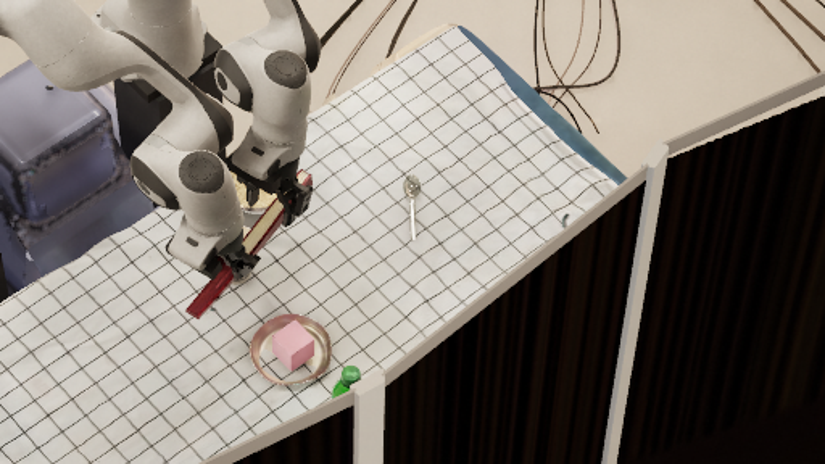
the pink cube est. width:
0.07 m
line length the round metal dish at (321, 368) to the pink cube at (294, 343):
0.07 m
